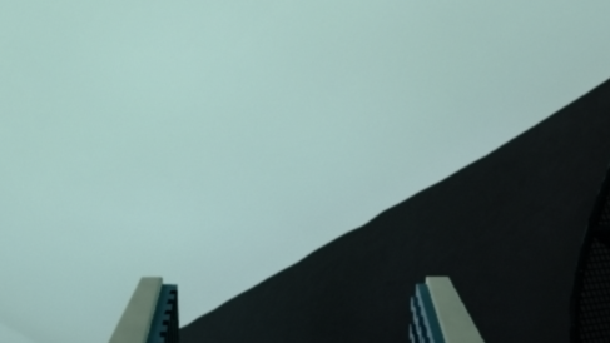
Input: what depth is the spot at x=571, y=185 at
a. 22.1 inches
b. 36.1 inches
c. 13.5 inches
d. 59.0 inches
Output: a. 22.1 inches
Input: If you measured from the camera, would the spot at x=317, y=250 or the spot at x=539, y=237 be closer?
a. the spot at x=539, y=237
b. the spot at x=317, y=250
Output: a. the spot at x=539, y=237
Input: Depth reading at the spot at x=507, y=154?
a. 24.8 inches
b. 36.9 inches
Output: a. 24.8 inches
